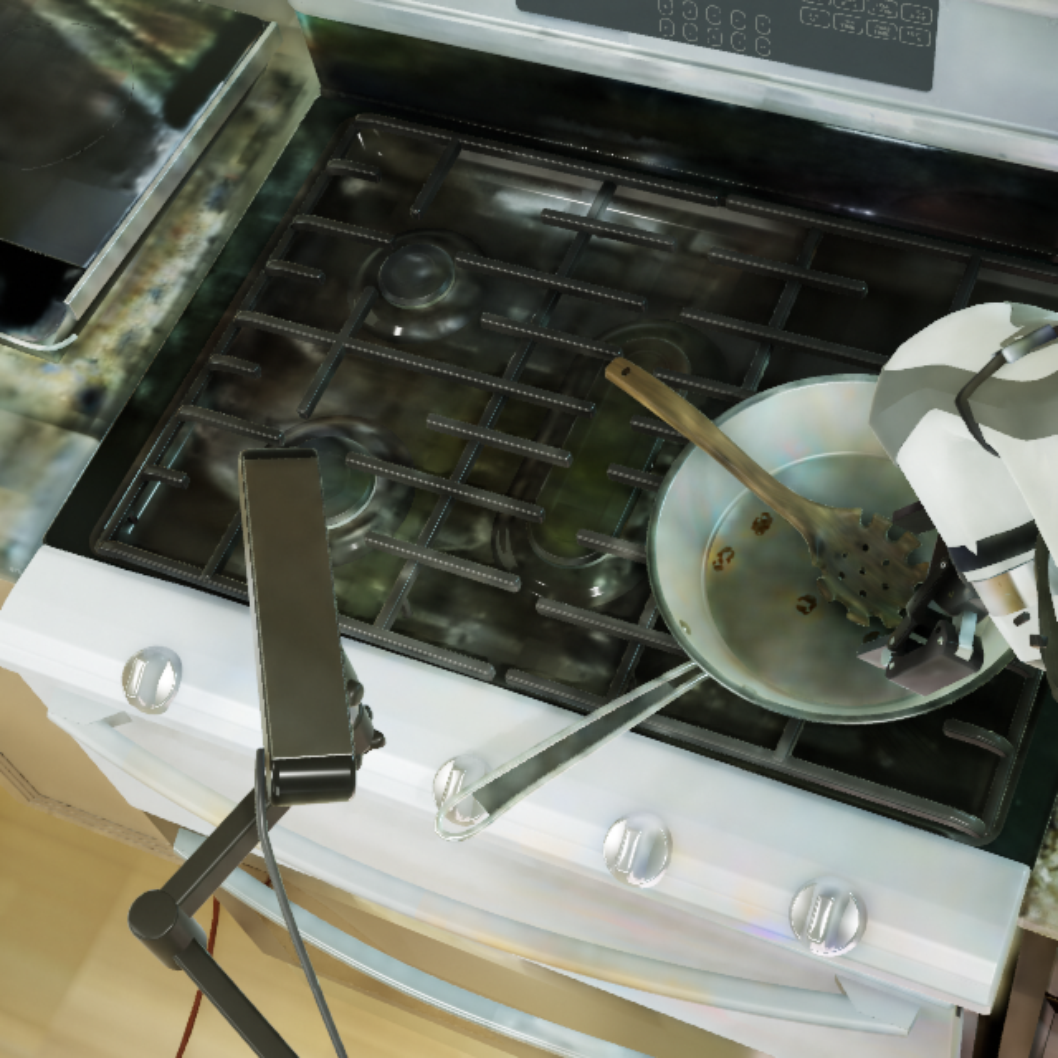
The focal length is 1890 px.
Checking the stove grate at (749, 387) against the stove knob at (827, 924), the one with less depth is the stove knob.
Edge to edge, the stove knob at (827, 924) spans 5 cm.
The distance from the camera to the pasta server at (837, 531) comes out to 128 cm.
